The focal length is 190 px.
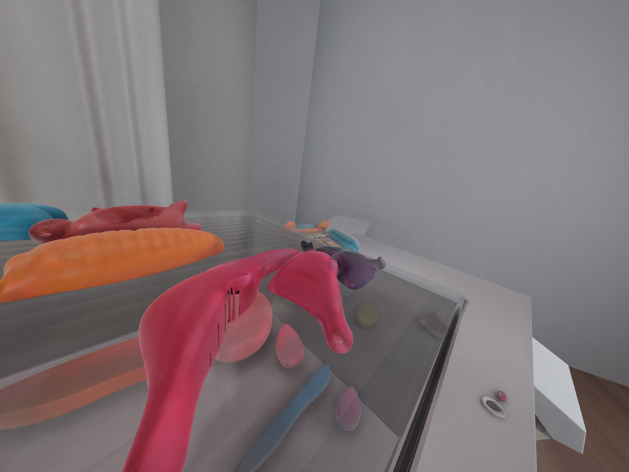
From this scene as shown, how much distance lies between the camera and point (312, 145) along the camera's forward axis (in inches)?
57.05

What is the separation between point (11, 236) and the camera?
0.10 m

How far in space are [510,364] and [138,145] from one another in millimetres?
1063

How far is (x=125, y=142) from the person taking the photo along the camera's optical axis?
632 millimetres

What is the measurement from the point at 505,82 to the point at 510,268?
3.325 feet

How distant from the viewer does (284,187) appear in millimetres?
1574

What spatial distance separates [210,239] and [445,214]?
1.41 meters

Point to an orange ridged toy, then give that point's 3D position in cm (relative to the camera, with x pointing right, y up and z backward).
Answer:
(104, 252), at (-8.9, -0.7, -8.0)

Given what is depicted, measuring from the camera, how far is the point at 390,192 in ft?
4.25

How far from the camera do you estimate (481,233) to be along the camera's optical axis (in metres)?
1.14

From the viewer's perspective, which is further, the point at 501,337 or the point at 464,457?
the point at 501,337

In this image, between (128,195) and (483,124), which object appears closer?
(128,195)

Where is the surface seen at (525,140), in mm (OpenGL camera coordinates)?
(1105, 500, -989)

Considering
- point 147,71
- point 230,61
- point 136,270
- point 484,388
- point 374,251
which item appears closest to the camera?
point 136,270

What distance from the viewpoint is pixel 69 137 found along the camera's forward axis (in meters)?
0.52

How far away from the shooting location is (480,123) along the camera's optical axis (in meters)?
1.04

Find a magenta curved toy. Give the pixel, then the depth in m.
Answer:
(185,329), 0.048 m

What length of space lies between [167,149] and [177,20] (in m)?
0.72

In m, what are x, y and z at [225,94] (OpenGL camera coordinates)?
(-0.570, 0.910, -1.212)

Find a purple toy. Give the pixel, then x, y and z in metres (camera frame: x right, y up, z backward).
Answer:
(348,262), at (0.020, -0.016, -0.113)
